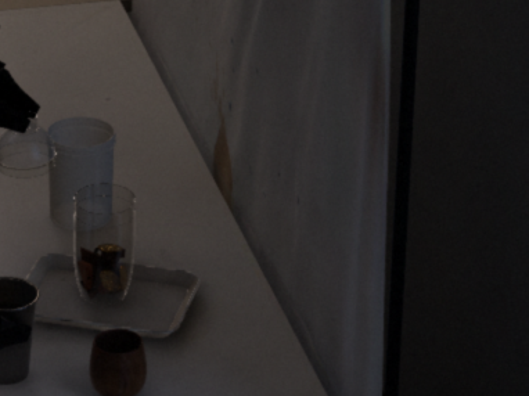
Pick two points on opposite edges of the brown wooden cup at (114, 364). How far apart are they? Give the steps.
Physical size ≈ 7.4 cm
Edge pixels: (90, 364), (146, 364)
Apparent size = 146 − 90 = 56 px
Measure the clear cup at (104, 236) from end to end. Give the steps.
Physical size ≈ 16.9 cm
Edge pixels: (104, 183), (104, 304)
Apparent size = 304 − 183 = 121 px
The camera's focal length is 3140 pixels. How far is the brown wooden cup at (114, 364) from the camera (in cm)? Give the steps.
Distance = focal length × physical size / apparent size = 3140 × 7.4 / 56 = 414.9 cm
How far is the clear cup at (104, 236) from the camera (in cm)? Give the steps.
Distance = focal length × physical size / apparent size = 3140 × 16.9 / 121 = 438.6 cm
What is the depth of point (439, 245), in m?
5.103
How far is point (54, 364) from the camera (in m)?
4.235
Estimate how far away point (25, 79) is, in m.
5.003
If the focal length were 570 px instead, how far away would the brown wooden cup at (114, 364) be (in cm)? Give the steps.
Distance = focal length × physical size / apparent size = 570 × 7.4 / 56 = 75.3 cm
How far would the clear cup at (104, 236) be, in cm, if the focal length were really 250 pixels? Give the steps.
Distance = focal length × physical size / apparent size = 250 × 16.9 / 121 = 34.9 cm
